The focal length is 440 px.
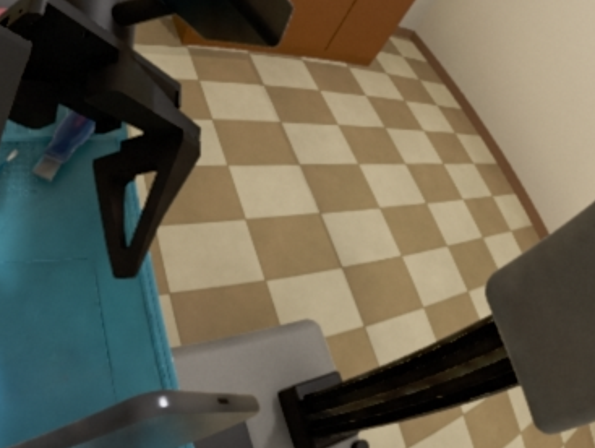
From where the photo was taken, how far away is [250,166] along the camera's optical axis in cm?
150.9

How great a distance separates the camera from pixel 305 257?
1419 mm

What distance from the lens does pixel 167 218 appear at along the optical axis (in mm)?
1248

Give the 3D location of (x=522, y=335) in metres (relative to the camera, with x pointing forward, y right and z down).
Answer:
(0.347, 0.202, 0.099)

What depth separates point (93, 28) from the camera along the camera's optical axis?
6.11 inches

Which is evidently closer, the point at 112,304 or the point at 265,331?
the point at 112,304

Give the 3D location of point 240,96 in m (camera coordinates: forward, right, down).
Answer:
(1.682, -0.220, -0.510)

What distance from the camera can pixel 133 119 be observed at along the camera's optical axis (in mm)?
194

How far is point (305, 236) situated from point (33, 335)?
121.2cm

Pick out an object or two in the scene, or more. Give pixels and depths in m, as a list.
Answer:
- grey phone (143, 429): 0.123 m
- blue handled pry knife (81, 125): 0.361 m

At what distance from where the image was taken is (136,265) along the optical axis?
202mm

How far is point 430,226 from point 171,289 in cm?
114.7

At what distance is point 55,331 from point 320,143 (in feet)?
5.084

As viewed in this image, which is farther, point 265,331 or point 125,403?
point 265,331

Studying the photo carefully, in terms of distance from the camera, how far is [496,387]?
488 millimetres

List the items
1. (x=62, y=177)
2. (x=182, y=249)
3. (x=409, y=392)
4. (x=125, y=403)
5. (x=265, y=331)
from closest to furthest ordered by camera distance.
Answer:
1. (x=125, y=403)
2. (x=62, y=177)
3. (x=409, y=392)
4. (x=265, y=331)
5. (x=182, y=249)

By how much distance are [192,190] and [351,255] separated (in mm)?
589

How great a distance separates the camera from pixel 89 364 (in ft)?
0.938
